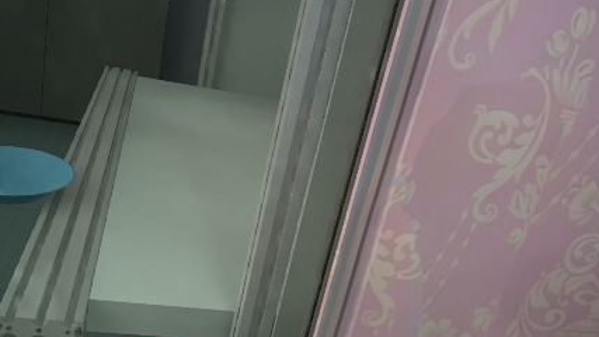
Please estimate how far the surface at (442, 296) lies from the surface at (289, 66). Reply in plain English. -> Straight line: 27 centimeters.
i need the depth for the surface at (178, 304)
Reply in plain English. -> I'd estimate 74 centimeters.
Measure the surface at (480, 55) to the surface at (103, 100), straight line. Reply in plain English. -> It comes to 113 centimeters.
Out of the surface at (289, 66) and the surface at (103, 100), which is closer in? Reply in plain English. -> The surface at (289, 66), by the look of it.
